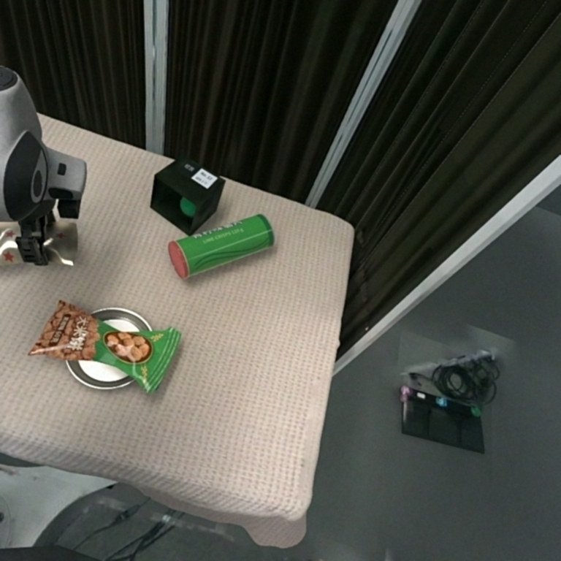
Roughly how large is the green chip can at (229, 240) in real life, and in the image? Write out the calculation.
Actual span ~ 18.2 cm
Opposite edges: (184, 257), (272, 226)
Apparent span = sqrt((272 - 184)**2 + (257 - 226)**2) = 93 px
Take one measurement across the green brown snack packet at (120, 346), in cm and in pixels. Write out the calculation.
Actual span ~ 20.3 cm
Opposite edges: (46, 324), (170, 362)
Apparent span = sqrt((170 - 46)**2 + (362 - 324)**2) = 130 px
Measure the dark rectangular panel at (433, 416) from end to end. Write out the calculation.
Actual span ~ 30.4 cm
Opposite edges: (401, 409), (482, 429)
Apparent span = sqrt((482 - 401)**2 + (429 - 409)**2) = 83 px
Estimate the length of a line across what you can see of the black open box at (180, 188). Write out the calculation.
Actual span ~ 13.8 cm
Opposite edges: (158, 172), (214, 213)
Apparent span = sqrt((214 - 158)**2 + (213 - 172)**2) = 69 px
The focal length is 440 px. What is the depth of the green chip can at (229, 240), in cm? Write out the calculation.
Depth = focal length * actual span / apparent span = 440 * 18.2 / 93 = 86.1 cm
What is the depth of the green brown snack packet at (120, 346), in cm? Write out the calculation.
Depth = focal length * actual span / apparent span = 440 * 20.3 / 130 = 68.7 cm
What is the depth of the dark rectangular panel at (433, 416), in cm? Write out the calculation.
Depth = focal length * actual span / apparent span = 440 * 30.4 / 83 = 161.2 cm
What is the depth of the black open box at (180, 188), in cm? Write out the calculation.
Depth = focal length * actual span / apparent span = 440 * 13.8 / 69 = 88.0 cm
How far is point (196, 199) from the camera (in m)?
0.82
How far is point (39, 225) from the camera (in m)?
0.70
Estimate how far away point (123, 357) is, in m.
0.70
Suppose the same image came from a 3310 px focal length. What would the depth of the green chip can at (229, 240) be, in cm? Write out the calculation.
Depth = focal length * actual span / apparent span = 3310 * 18.2 / 93 = 647.8 cm
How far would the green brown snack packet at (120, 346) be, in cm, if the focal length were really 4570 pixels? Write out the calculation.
Depth = focal length * actual span / apparent span = 4570 * 20.3 / 130 = 713.6 cm
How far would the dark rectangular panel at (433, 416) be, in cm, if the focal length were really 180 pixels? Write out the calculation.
Depth = focal length * actual span / apparent span = 180 * 30.4 / 83 = 65.9 cm
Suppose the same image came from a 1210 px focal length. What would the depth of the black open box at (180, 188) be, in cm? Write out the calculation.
Depth = focal length * actual span / apparent span = 1210 * 13.8 / 69 = 242.0 cm
